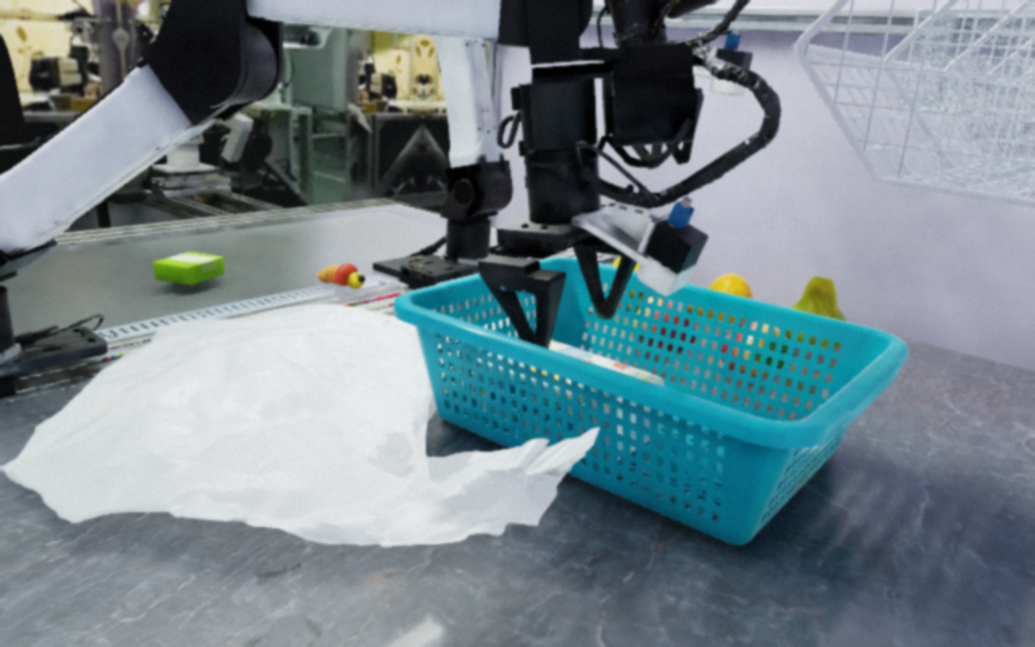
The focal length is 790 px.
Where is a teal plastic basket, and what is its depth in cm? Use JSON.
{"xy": [755, 456], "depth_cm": 47.9}
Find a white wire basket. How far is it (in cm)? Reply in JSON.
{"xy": [1020, 34], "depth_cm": 27.4}
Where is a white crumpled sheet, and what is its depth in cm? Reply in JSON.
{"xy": [142, 430], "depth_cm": 54.6}
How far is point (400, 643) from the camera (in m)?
0.42
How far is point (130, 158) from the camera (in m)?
0.60
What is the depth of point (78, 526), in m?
0.50
